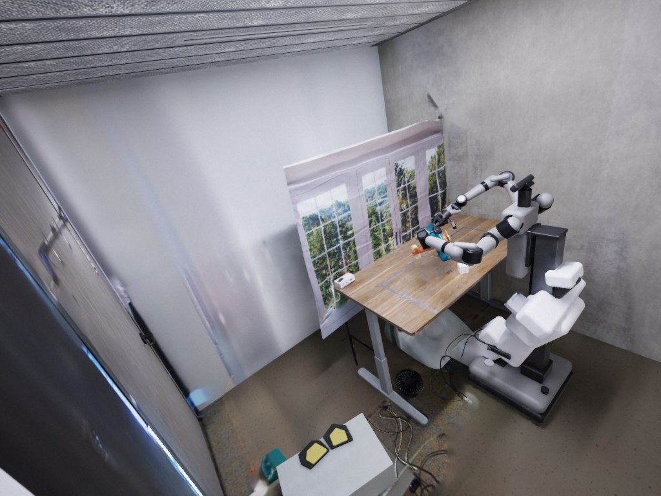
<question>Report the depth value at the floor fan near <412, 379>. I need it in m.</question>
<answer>approx. 2.19m</answer>
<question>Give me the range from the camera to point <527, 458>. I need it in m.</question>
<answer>approx. 1.67m</answer>
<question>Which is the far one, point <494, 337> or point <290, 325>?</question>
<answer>point <290, 325></answer>
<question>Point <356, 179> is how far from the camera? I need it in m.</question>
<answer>approx. 1.99m</answer>
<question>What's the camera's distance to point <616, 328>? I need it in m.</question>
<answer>approx. 2.11m</answer>
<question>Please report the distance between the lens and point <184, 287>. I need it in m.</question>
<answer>approx. 2.18m</answer>
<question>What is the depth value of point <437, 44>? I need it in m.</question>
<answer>approx. 2.28m</answer>
